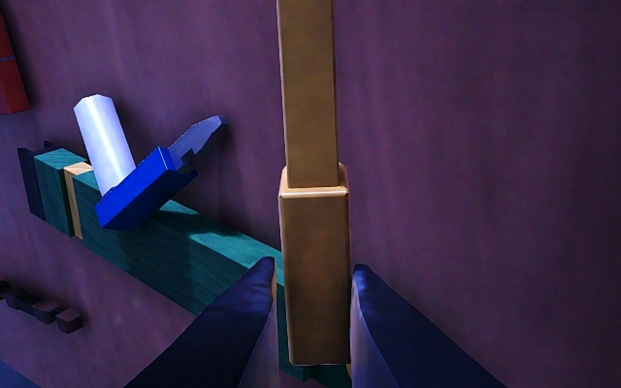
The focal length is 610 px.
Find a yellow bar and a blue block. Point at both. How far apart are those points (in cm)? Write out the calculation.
Yellow bar: at (310, 309), depth ≈ 9.9 cm
Blue block: at (144, 186), depth ≈ 16.9 cm
Offset in the image plane ≈ 5.1 cm
Depth offset = 16.9 - 9.9 = 7.0 cm
Total distance = √(offset in the image plane² + depth offset²) = √(5.1² + 7.0²) = 8.7 cm
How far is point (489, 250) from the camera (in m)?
0.124
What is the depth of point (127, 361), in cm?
26.0
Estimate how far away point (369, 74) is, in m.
0.130
